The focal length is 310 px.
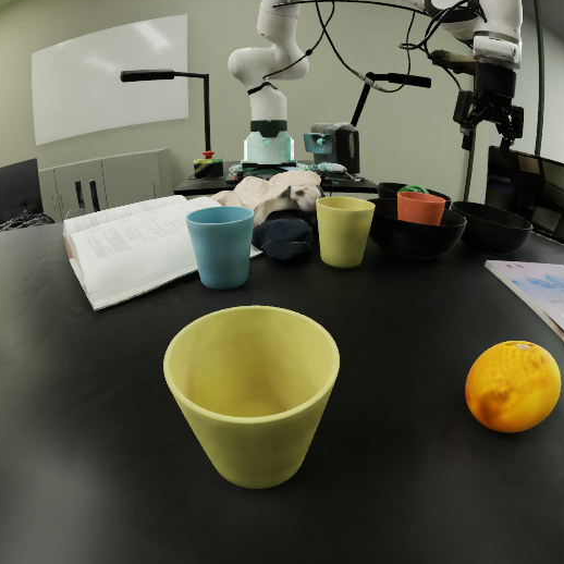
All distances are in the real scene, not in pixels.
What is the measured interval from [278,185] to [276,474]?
427 mm

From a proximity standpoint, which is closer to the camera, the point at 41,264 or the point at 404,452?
the point at 404,452

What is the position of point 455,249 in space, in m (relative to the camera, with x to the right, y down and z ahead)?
(0.304, -0.056, 0.487)

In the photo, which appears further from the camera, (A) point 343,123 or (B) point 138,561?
(A) point 343,123

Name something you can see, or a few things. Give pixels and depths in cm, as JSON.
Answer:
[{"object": "blue cup", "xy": [216, 243], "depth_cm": 31.5}, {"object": "stop button", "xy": [210, 170], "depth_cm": 92.7}, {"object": "yellow cup", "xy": [255, 362], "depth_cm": 17.8}, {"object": "open white book", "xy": [135, 265], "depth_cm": 35.4}]

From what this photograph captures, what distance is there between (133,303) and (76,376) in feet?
0.400

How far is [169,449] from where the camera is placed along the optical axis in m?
0.169

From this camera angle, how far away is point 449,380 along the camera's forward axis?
0.222 m

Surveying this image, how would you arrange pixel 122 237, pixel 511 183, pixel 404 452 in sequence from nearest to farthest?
1. pixel 404 452
2. pixel 122 237
3. pixel 511 183

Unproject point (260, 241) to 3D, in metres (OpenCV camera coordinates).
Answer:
(-0.031, -0.060, 0.452)

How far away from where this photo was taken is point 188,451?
0.556 feet

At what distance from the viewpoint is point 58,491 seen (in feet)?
0.408

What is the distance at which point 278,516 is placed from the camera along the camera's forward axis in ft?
0.439

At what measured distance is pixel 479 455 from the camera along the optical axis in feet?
0.513

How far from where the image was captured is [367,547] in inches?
4.53

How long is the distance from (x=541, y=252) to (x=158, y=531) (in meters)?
0.759

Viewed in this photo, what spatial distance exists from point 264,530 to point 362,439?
0.086 meters

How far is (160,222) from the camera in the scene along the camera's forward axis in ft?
1.392
